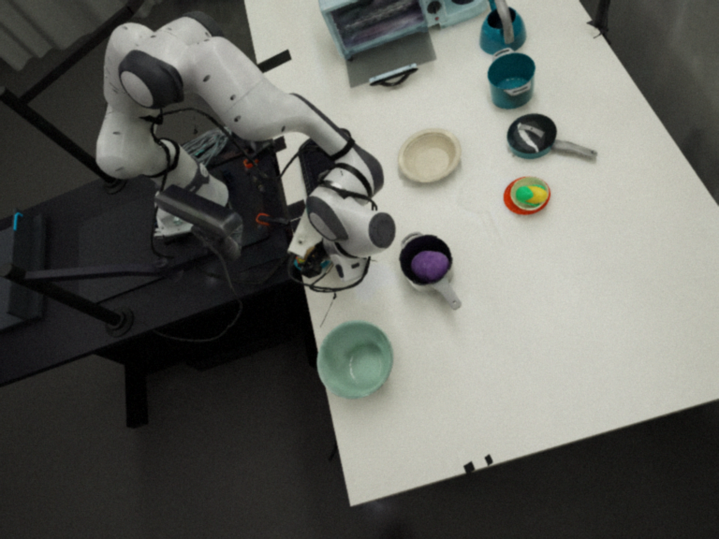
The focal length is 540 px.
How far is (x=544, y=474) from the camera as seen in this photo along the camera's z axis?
1.71m

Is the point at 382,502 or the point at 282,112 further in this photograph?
the point at 382,502

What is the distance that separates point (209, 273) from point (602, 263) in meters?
0.93

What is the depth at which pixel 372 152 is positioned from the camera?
1.44 m

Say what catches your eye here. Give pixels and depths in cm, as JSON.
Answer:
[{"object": "cookware", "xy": [533, 133], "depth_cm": 127.7}, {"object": "teal frying pan", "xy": [566, 144], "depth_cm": 125.7}, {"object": "black saucepan", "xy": [447, 293], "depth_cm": 114.7}, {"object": "teal pot", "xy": [512, 94], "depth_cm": 128.6}, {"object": "large mint green bowl", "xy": [358, 346], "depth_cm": 122.0}, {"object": "beige bowl", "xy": [432, 149], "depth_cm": 138.9}]

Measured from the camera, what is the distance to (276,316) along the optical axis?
6.690 ft

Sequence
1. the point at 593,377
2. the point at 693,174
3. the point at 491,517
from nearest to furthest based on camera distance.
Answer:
1. the point at 593,377
2. the point at 693,174
3. the point at 491,517

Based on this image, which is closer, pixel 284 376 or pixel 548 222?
pixel 548 222

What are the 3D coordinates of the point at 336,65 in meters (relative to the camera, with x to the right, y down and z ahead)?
(-0.068, -0.608, 1.611)

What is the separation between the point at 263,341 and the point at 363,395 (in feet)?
3.33

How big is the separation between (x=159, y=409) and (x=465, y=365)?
153.2 cm

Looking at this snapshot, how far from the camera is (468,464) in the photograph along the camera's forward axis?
3.504 ft

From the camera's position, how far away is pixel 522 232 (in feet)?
4.03

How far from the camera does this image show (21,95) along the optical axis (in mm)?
1400

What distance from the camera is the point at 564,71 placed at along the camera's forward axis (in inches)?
53.83

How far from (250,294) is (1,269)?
559mm

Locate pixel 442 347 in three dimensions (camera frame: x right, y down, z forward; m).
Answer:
(0.180, 0.170, 1.177)

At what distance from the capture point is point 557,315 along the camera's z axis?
3.715 ft
